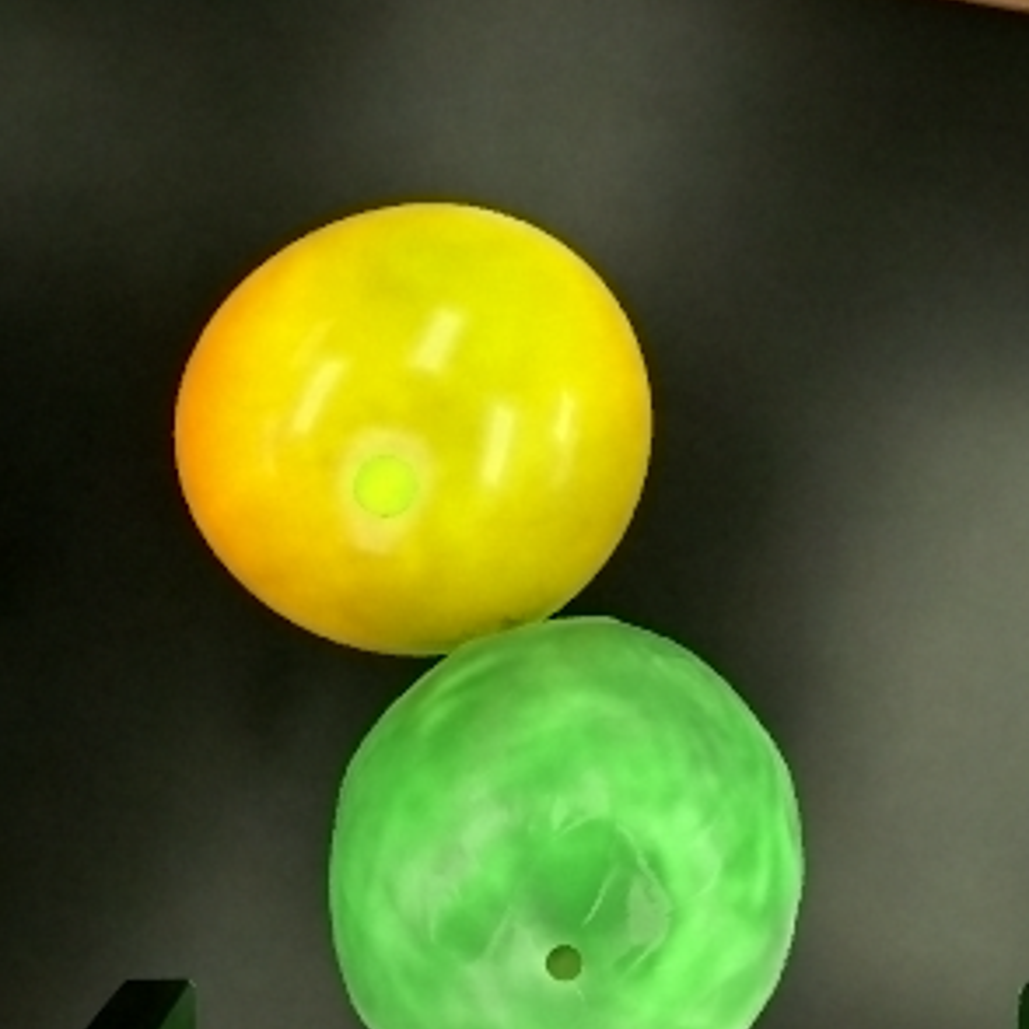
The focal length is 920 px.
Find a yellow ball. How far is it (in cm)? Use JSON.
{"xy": [407, 372], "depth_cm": 12.3}
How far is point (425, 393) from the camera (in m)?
0.123
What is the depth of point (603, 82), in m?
0.178
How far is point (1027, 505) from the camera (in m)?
0.186
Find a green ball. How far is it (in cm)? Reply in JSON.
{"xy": [621, 782], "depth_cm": 12.0}
